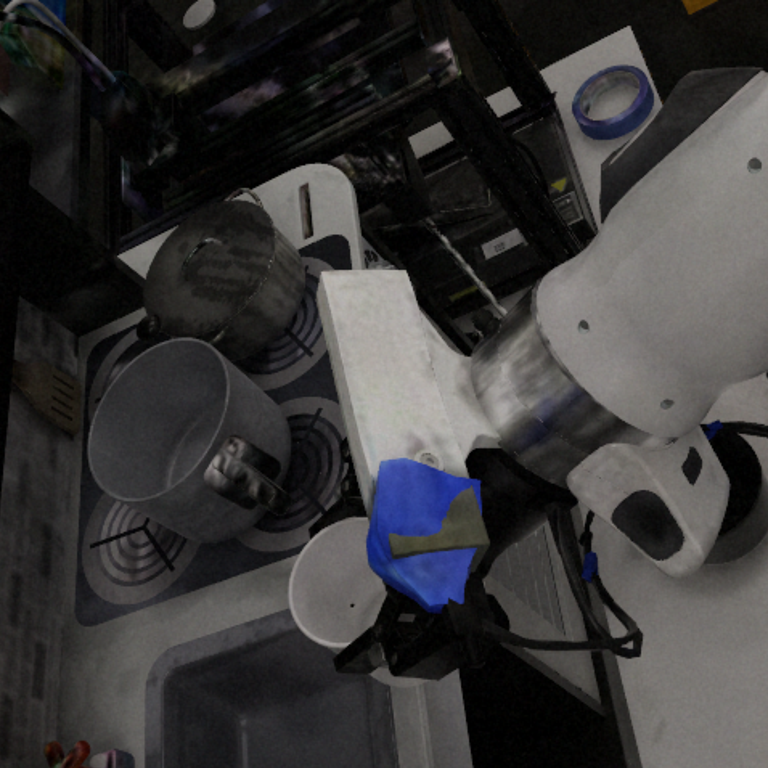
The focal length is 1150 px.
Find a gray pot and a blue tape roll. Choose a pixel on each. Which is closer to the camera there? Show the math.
Gray pot: at (219, 469), depth: about 72.2 cm
Blue tape roll: at (635, 116), depth: about 146.7 cm
Comparison: 72.2 < 146.7
Closer: gray pot
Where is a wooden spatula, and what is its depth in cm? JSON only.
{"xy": [49, 383], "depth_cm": 91.3}
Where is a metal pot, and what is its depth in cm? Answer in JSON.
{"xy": [278, 278], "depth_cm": 84.5}
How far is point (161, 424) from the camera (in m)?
0.849
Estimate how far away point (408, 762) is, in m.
0.662
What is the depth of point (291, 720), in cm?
77.4
